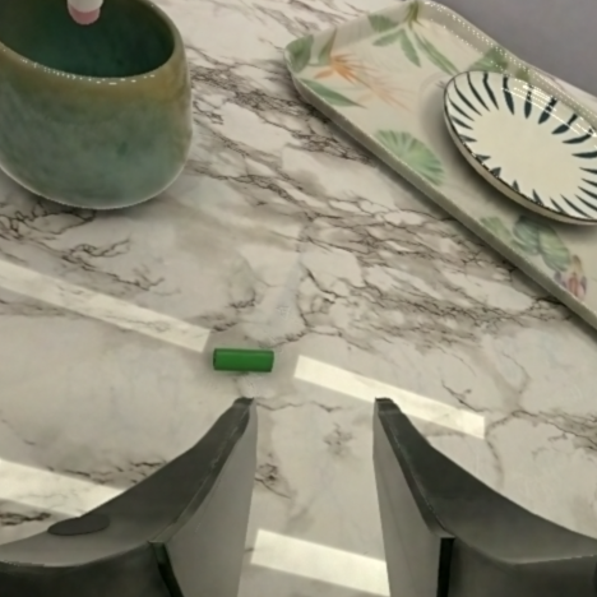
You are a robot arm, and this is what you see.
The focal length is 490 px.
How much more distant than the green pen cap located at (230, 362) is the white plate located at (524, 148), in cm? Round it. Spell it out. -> Twenty-one centimetres.
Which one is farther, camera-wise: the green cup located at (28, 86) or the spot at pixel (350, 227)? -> The spot at pixel (350, 227).
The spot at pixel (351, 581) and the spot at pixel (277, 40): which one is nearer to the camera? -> The spot at pixel (351, 581).
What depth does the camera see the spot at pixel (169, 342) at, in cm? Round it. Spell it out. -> Twenty-six centimetres.
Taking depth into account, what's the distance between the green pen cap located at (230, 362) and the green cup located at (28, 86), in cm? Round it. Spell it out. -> Fifteen centimetres.
